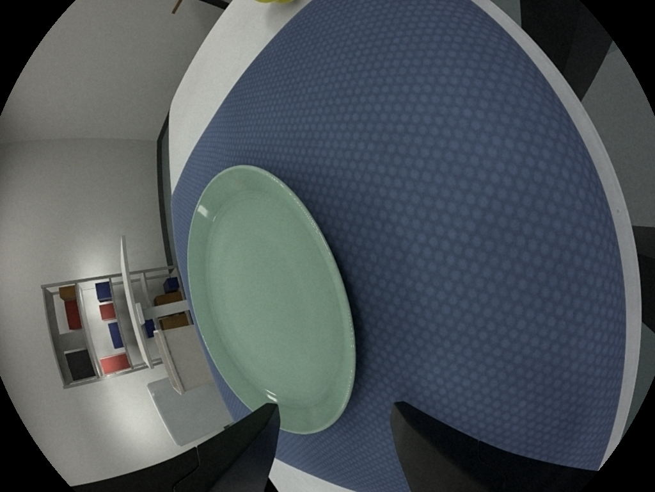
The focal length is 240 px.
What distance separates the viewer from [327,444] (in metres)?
0.151

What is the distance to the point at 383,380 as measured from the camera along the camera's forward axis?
11.6cm

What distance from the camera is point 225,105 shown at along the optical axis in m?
0.194

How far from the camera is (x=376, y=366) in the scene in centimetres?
11.8

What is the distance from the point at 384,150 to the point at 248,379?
214mm

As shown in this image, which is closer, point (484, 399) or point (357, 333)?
point (484, 399)

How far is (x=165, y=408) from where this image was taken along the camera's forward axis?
1164mm

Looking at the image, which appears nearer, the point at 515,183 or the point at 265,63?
the point at 515,183

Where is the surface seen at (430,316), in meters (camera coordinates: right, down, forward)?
(0.045, 0.031, 0.098)

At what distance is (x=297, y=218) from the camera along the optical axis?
13.1 centimetres

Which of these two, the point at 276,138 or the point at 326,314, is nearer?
the point at 326,314

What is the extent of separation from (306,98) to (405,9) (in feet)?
0.273

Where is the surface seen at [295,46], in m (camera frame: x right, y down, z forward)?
(-0.023, -0.144, 0.133)

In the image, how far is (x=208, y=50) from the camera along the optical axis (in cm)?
34.3

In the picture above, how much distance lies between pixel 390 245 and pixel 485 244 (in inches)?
1.68

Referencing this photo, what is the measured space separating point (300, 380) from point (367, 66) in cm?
19.8

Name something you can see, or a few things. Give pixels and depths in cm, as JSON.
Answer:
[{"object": "green plate", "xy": [247, 330], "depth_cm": 18.7}, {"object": "desk", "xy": [183, 305], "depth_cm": 143.8}]

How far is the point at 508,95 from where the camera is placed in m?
0.065
